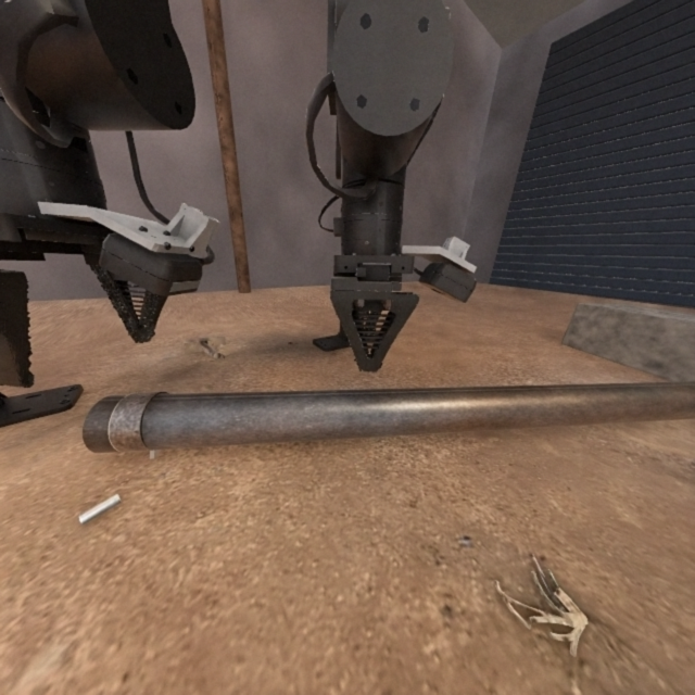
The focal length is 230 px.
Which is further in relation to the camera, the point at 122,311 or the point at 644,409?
the point at 644,409

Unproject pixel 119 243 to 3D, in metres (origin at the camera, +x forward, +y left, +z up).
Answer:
(0.136, 0.134, 0.061)

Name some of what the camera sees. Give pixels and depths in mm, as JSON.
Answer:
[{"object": "dry root tuft", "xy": [575, 620], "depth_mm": 139}, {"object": "grey metal pipe", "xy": [262, 417], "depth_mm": 239}, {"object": "rusty brown ring", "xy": [128, 419], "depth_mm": 219}, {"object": "grey-brown debris", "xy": [212, 343], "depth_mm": 521}]

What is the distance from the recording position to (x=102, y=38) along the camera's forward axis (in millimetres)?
100

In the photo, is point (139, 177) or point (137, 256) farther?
point (139, 177)

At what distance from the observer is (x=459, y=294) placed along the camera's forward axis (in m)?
0.208

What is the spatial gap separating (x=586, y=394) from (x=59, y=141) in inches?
21.26

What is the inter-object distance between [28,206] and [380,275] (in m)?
0.221

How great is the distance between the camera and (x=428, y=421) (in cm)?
26.7

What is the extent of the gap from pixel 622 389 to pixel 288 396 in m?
0.458

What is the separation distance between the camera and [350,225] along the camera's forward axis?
20.0 cm

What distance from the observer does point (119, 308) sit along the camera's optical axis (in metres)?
0.227

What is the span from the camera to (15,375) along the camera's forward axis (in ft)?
0.461

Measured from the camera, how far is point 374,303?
7.18 inches

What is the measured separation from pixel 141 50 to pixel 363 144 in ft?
0.381

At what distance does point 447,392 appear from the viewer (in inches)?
11.28

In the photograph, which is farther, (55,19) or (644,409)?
(644,409)

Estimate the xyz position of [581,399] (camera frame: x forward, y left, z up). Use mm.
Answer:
(304, -307, -68)
